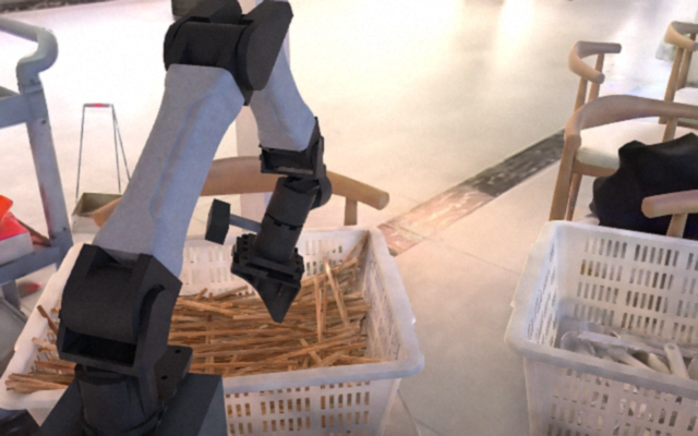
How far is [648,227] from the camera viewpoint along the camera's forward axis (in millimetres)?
1516

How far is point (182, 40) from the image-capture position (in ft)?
2.119

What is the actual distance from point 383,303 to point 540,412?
0.909 feet

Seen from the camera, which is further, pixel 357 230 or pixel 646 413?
pixel 357 230

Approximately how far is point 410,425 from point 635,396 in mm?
329

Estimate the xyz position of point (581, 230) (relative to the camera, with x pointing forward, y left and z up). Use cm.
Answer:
(121.3, -42.1, -2.3)

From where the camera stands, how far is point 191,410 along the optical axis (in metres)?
0.608

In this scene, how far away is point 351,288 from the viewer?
3.943ft

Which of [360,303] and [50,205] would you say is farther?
[50,205]

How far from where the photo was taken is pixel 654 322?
1.269 meters

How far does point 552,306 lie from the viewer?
1.189m

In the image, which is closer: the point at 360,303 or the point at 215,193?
the point at 360,303

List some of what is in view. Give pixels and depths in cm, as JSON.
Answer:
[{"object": "utensil", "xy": [676, 364], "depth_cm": 108.8}, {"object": "wooden chair", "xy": [650, 209], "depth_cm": 115.5}]

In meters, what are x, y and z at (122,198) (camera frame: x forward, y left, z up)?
(0.579, 0.195, 0.016)

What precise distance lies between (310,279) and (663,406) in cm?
58.8

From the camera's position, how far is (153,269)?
1.790 ft

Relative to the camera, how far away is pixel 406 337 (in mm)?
917

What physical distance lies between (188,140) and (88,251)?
0.128 metres
